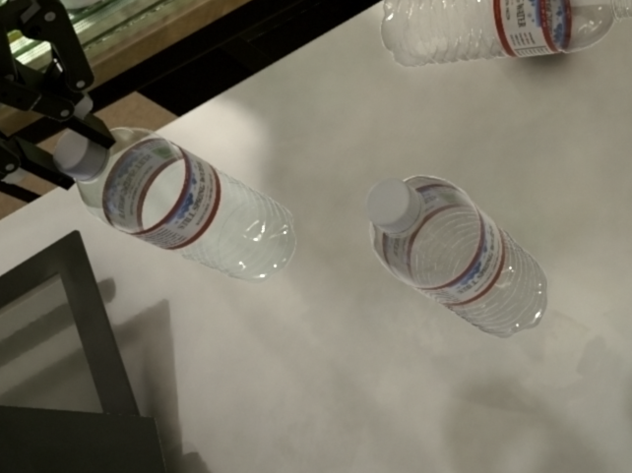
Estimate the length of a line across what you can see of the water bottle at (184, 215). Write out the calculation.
True size: about 6.0 cm
Edges: (165, 249), (213, 166)
Apparent size = sqrt((213 - 165)^2 + (249 - 166)^2) = 96 px
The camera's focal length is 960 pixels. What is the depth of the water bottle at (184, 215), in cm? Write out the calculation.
Distance = focal length * true size / apparent size = 960 * 6.0 / 96 = 60.0 cm
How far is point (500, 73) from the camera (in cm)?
73.8
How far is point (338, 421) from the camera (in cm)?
67.7
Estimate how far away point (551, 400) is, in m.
0.617
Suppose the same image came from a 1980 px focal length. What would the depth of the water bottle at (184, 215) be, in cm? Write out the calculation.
Distance = focal length * true size / apparent size = 1980 * 6.0 / 96 = 123.8 cm
